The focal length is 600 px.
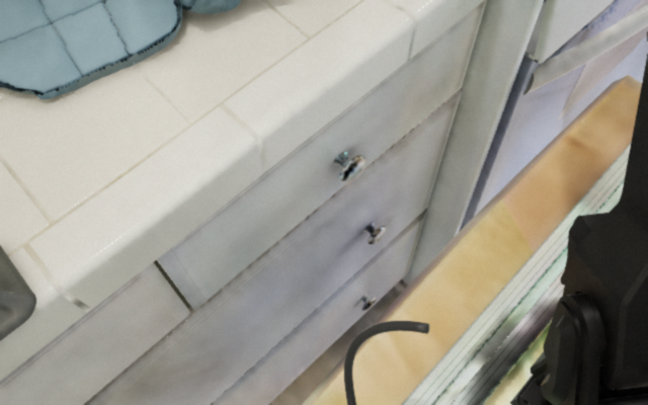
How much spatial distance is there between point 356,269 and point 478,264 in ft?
1.37

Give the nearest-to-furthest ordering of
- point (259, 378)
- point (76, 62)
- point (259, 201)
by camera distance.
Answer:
point (76, 62) → point (259, 201) → point (259, 378)

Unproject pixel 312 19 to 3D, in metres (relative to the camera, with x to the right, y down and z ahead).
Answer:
(-0.009, -0.140, 0.459)

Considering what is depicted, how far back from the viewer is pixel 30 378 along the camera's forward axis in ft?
1.41

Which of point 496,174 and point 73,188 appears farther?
point 496,174

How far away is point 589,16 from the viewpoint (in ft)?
1.96

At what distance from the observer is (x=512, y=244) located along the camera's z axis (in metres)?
0.49

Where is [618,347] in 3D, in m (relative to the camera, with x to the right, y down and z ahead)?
(0.127, 0.063, 0.259)

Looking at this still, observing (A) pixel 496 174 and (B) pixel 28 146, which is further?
(A) pixel 496 174

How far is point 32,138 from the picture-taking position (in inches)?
16.30

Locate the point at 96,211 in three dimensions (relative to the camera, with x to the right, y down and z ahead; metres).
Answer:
(-0.147, 0.006, 0.388)

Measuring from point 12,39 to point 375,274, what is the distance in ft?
2.24

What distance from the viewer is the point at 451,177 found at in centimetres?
83.2

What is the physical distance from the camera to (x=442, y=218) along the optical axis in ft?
3.07

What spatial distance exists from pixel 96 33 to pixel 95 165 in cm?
11.0

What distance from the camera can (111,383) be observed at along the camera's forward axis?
54.2cm

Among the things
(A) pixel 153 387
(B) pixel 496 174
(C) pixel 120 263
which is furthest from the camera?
(B) pixel 496 174

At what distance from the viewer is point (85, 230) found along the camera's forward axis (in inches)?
15.04

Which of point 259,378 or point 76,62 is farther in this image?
point 259,378

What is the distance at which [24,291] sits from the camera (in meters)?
0.36

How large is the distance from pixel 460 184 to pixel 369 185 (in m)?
0.21

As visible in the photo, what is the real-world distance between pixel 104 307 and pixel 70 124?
0.13 meters

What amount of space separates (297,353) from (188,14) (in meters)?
0.65
